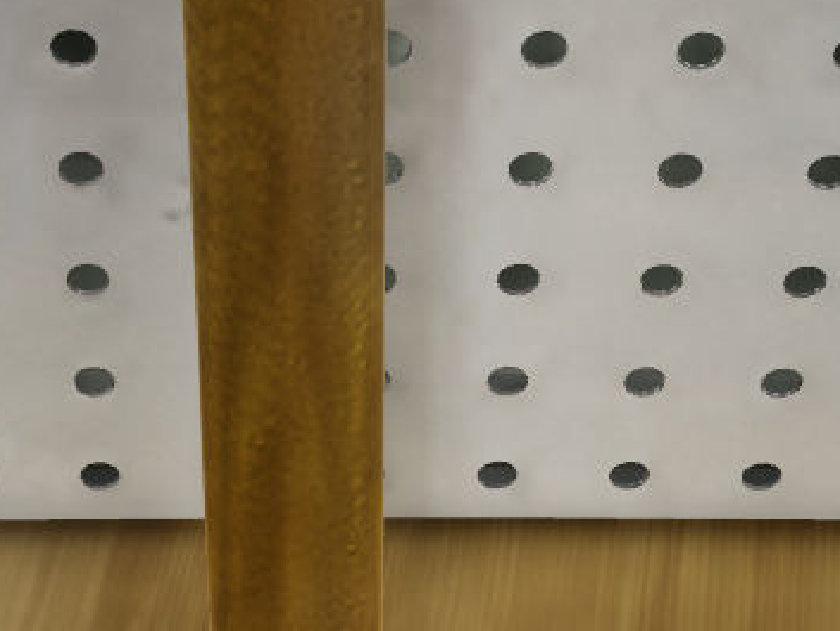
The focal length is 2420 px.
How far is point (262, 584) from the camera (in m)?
0.366
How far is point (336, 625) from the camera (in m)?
0.371
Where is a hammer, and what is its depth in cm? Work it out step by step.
Location: (305, 363)
Endpoints: (198, 323), (384, 323)
Span in pixels = 384 - 198 = 186 px
Actual span ~ 2.6 cm
Depth = focal length * actual span / span in pixels = 2420 * 2.6 / 186 = 33.8 cm
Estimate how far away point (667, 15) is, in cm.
38.5
